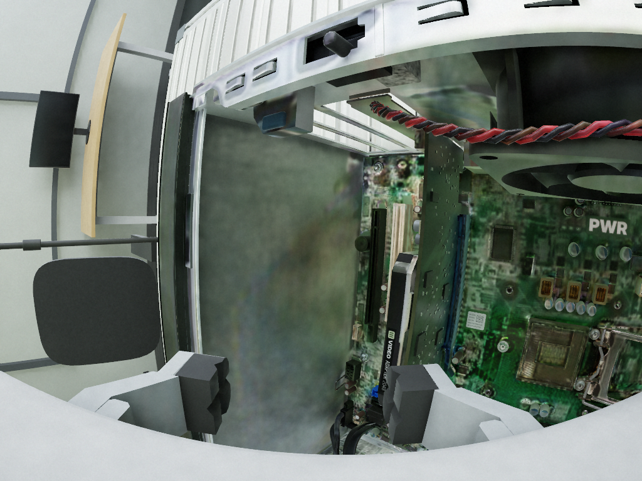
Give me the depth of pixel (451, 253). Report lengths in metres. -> 0.182 m
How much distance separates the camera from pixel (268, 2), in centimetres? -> 34.7 cm
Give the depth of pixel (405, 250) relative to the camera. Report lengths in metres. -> 0.214 m
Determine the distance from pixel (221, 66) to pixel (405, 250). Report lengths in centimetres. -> 40.2 cm
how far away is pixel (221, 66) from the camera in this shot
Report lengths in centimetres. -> 41.9 cm
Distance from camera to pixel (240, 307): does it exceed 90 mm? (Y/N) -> Y
